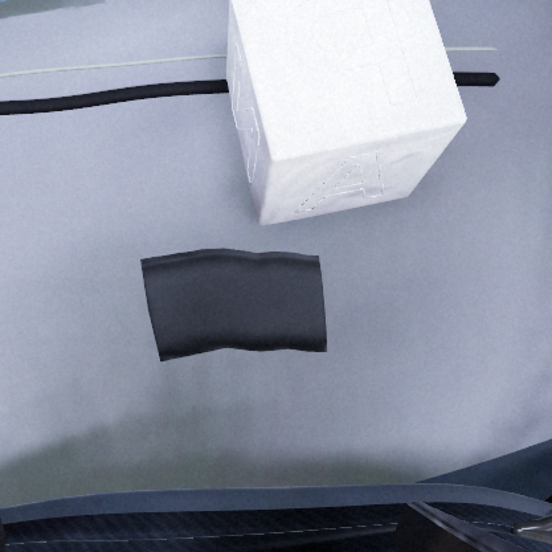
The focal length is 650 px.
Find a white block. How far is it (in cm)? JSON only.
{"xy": [356, 107], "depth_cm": 16.9}
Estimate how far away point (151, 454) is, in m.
0.201
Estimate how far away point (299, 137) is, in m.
0.168
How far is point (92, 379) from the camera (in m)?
0.201
